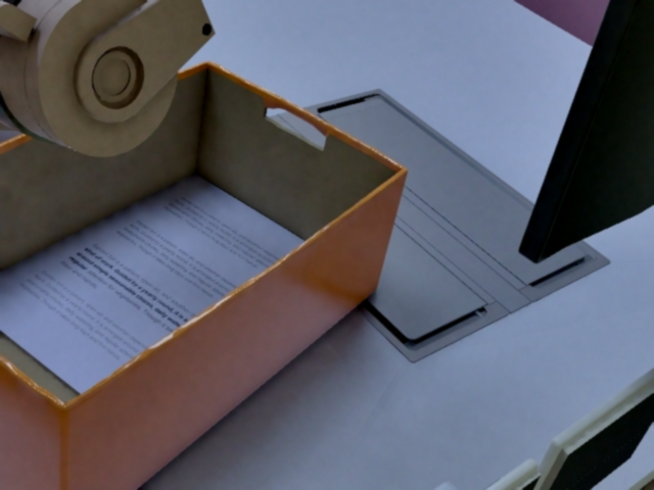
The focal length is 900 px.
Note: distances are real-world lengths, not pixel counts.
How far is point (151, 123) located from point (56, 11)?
0.201 ft

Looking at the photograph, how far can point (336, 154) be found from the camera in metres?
0.841

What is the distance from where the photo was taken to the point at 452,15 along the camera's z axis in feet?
4.766

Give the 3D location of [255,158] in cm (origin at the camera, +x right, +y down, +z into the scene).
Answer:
(-7.2, -8.7, 90.9)

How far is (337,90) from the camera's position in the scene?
119.6cm

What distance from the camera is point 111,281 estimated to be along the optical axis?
0.816m

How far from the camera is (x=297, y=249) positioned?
0.686m

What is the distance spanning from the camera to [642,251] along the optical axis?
1.032 metres

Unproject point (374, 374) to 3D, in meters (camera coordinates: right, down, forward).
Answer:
(0.043, 0.116, 0.808)

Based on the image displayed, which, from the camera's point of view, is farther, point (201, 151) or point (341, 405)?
point (201, 151)

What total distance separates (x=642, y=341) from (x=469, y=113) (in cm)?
42.7

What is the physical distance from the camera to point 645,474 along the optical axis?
30.45 inches

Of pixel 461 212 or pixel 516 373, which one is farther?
pixel 461 212

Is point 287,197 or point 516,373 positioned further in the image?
point 287,197

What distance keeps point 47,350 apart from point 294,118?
488mm

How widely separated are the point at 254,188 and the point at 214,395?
292 mm

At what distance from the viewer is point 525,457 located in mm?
764

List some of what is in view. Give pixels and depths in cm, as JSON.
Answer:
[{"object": "grey cable grommet panel", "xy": [432, 232], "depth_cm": 98.5}, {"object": "cable cover", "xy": [425, 306], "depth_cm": 88.5}]
